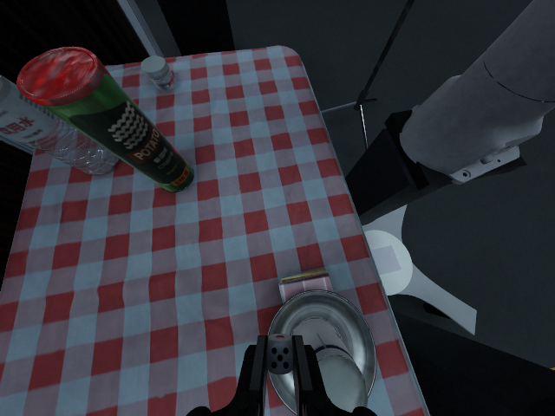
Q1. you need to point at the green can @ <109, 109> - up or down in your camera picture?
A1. Up.

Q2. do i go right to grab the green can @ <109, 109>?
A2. No.

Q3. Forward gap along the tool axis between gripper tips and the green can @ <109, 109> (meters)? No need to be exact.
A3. Approx. 0.08 metres.

